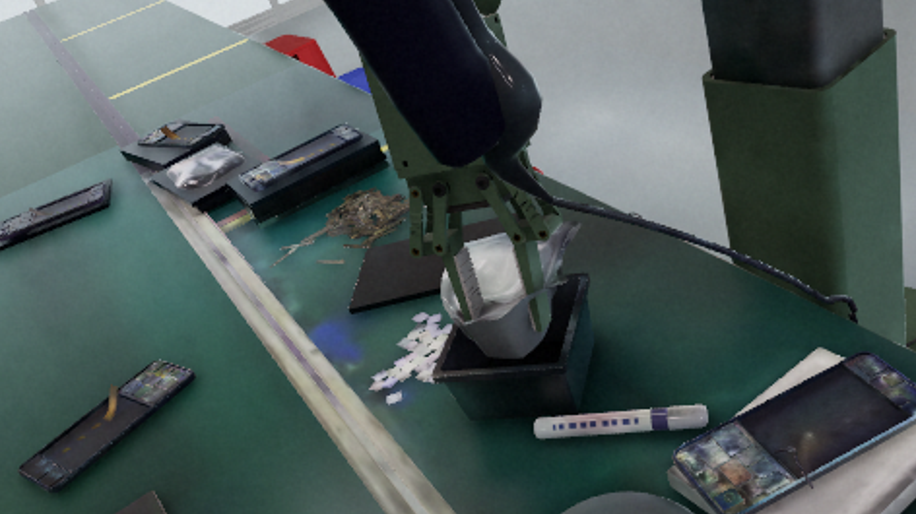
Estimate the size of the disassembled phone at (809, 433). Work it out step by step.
True size ≈ 17.1 cm
Edges: (698, 492), (911, 380)
Size in pixels = √((911 - 698)² + (492 - 380)²) = 241 px
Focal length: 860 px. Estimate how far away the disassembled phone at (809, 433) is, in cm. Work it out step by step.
Distance = focal length · true size / size in pixels = 860 · 17.1 / 241 = 61.0 cm
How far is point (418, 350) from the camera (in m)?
0.814
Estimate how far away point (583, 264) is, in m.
0.862
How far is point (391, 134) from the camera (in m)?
0.605
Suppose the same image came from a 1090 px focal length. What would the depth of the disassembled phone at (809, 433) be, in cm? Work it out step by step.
Distance = focal length · true size / size in pixels = 1090 · 17.1 / 241 = 77.3 cm
